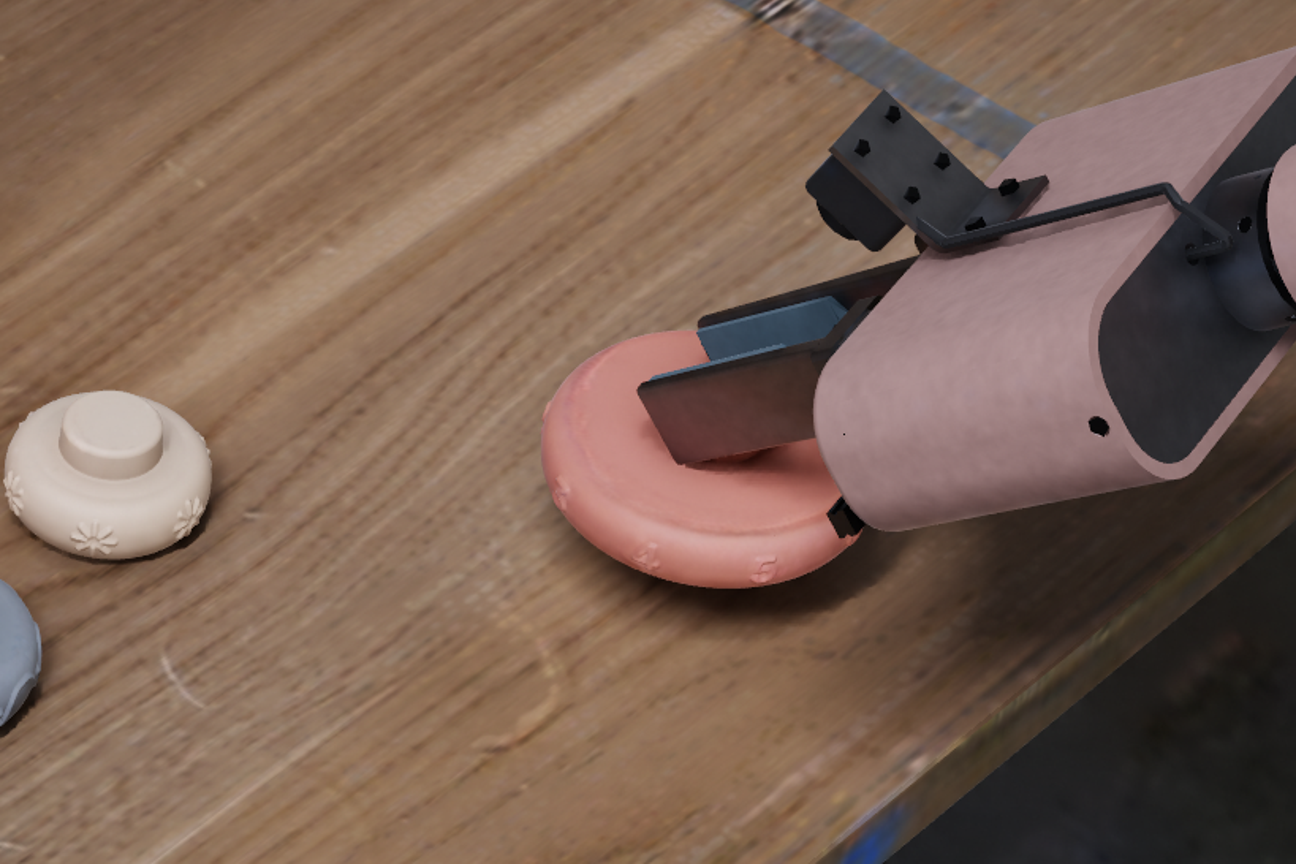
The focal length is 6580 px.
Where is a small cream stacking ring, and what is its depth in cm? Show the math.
Position in the image: (98, 454)
Endpoints: (5, 474), (211, 474)
Span in pixels = 211 − 5 = 206 px
Physical span ≈ 5.0 cm
Distance = focal length × physical span / span in pixels = 6580 × 5.0 / 206 = 159.7 cm
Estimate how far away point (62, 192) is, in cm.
171.1
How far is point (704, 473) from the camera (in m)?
1.60
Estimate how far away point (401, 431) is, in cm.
165.8
